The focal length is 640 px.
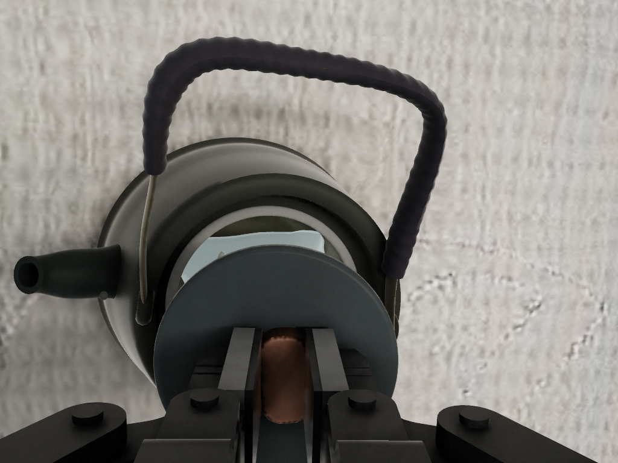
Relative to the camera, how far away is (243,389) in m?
0.118

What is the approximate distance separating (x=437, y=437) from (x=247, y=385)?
0.036 meters

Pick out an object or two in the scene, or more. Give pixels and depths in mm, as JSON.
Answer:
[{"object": "black kettle", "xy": [180, 199], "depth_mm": 181}]

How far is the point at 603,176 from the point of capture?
0.268m

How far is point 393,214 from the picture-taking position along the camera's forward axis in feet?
0.816

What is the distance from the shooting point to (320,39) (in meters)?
0.232

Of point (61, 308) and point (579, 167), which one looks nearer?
point (61, 308)

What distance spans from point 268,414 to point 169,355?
0.092ft

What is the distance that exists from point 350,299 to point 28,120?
131 millimetres

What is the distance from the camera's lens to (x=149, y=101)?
147mm

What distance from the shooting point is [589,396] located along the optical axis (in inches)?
11.16

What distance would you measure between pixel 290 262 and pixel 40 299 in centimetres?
11.5

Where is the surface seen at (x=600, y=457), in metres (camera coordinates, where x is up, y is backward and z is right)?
(-0.103, -0.290, 0.133)

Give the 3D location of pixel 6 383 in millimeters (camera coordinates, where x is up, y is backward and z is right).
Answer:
(-53, -224, -106)

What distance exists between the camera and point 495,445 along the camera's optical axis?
0.098 metres

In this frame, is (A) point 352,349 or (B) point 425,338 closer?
(A) point 352,349

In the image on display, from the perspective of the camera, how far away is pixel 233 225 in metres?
0.221

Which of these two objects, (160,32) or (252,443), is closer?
(252,443)
